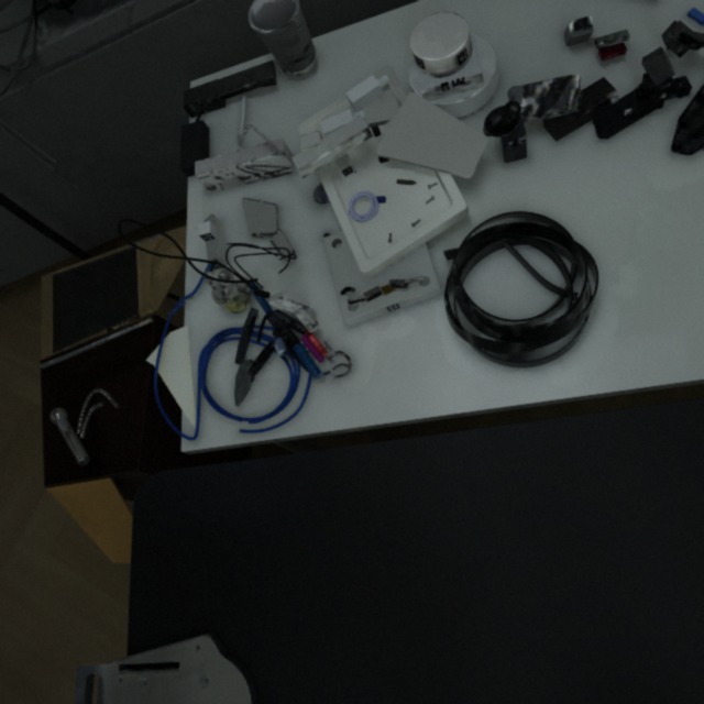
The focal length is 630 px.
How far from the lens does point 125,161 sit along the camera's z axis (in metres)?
1.780

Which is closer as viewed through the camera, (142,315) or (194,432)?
(194,432)

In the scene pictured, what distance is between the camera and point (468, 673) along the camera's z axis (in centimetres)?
81.8

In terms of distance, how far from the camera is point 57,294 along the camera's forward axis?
151.2 cm

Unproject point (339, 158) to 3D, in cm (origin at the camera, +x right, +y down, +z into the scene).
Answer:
(-2.1, -31.8, 104.5)

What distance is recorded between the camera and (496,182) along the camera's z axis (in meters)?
1.051

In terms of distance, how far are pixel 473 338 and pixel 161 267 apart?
0.841 meters

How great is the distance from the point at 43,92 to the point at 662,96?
1350mm

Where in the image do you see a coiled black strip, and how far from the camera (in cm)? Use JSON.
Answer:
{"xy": [548, 329], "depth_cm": 85.6}

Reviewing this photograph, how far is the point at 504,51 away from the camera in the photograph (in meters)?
1.126

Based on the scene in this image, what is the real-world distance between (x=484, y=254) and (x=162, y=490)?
0.642 metres

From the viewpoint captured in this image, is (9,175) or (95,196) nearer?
(9,175)

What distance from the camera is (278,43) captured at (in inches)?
44.86

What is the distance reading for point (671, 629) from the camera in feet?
2.521

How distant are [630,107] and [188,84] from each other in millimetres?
1081

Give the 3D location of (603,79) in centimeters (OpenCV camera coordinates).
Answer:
(40.1, -43.4, 101.1)

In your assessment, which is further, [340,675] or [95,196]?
[95,196]

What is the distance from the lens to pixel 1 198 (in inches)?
61.40
